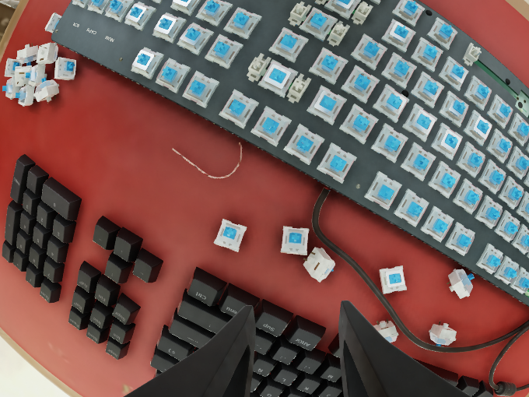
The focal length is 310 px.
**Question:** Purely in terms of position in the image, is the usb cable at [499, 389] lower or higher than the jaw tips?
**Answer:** lower

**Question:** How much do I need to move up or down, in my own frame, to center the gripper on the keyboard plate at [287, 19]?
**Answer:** 11.6 cm up

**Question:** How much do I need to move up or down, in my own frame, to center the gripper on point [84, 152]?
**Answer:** 4.7 cm up

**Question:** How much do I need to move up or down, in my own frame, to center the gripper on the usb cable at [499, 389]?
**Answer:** 15.1 cm down

